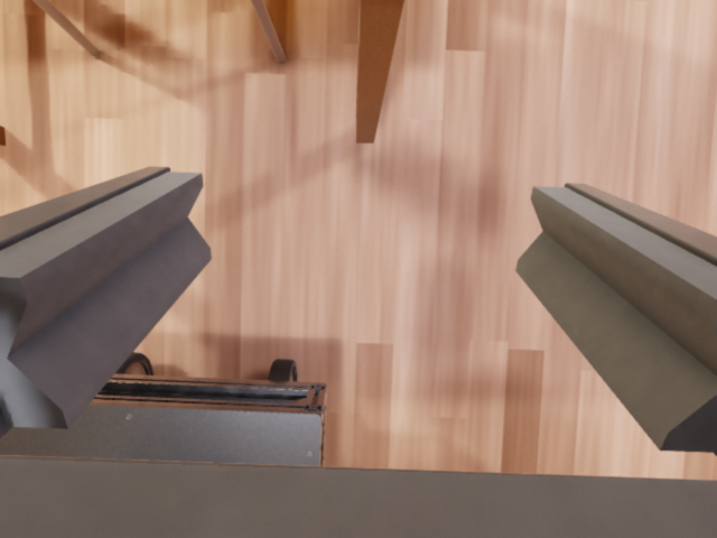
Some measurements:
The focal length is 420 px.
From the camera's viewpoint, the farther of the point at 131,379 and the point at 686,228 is the point at 131,379.
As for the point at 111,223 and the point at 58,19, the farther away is the point at 58,19.
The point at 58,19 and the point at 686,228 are 45.0 in apart.
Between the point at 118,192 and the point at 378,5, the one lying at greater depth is the point at 378,5.
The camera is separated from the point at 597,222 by 2.8 in.
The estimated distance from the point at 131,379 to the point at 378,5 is 27.4 in.
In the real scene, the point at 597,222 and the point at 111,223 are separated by 3.0 in, point to point.
